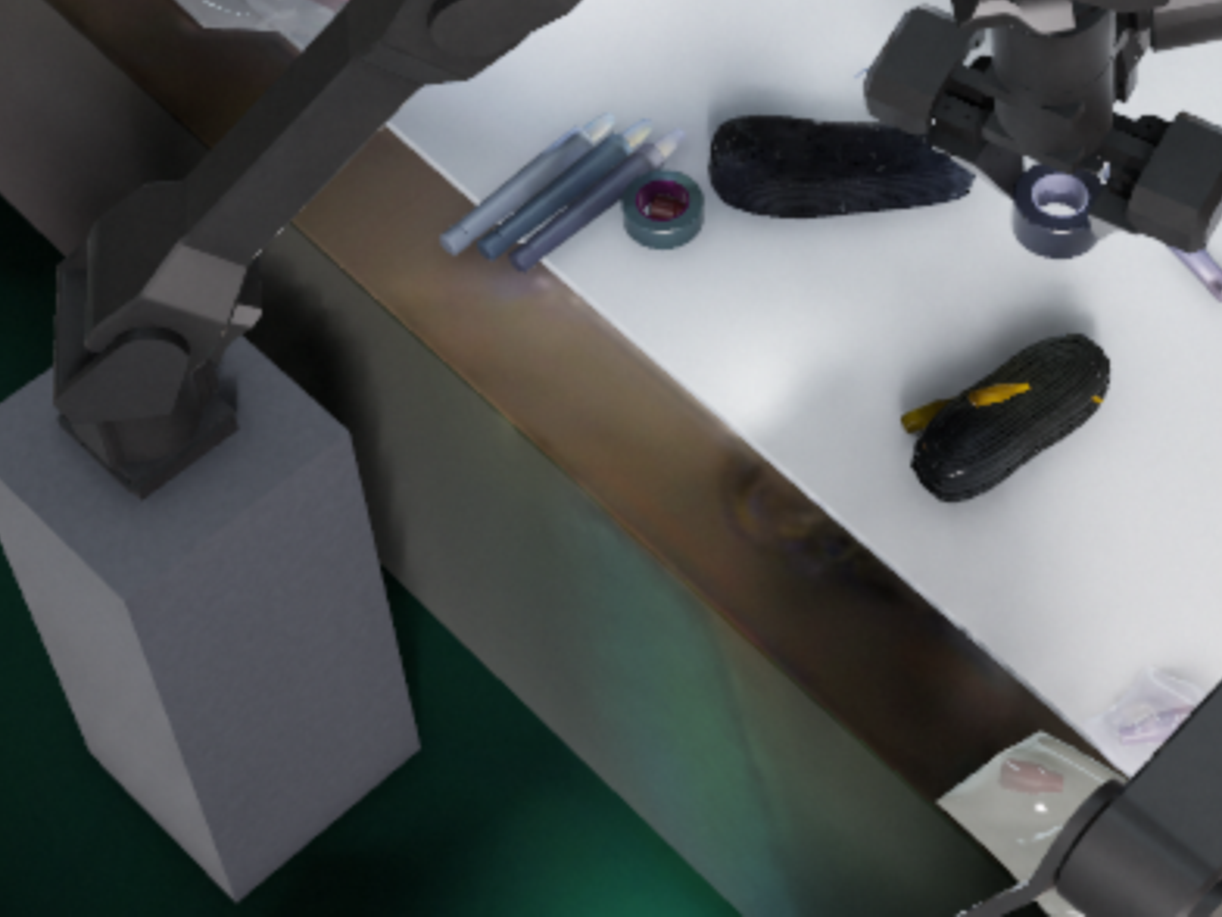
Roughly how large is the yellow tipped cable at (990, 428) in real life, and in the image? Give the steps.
True span ≈ 11.7 cm
Opposite edges: (914, 469), (1109, 364)
Apparent span = √((1109 − 914)² + (469 − 364)²) = 221 px
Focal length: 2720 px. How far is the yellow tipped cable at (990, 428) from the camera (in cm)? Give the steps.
Depth = focal length × true span ÷ apparent span = 2720 × 11.7 ÷ 221 = 144.0 cm
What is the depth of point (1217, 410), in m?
1.412
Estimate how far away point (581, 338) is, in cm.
143.5
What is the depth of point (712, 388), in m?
1.409
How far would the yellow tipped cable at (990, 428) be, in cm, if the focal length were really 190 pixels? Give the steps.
Depth = focal length × true span ÷ apparent span = 190 × 11.7 ÷ 221 = 10.1 cm
